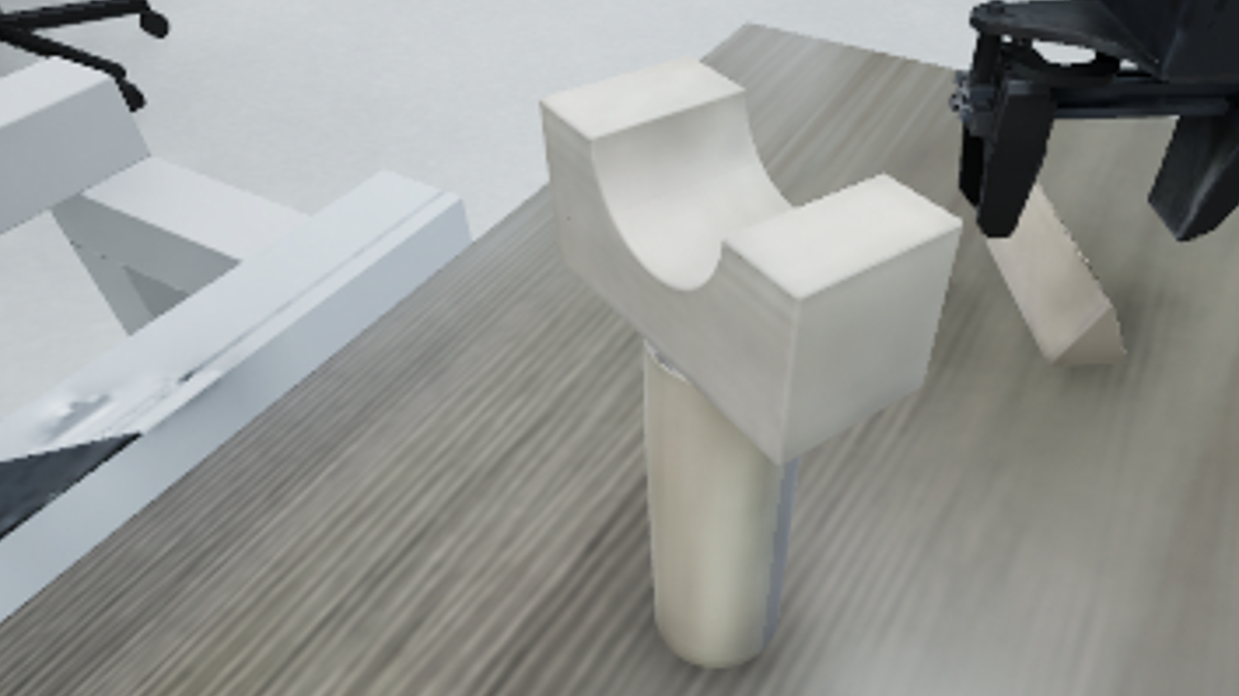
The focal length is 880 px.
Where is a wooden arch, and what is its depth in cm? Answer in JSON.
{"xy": [792, 337], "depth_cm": 10.7}
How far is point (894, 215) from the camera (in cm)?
11.5
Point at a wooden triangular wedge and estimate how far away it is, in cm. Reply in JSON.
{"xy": [1055, 285], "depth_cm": 28.1}
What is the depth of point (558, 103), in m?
0.134
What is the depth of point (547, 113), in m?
0.134
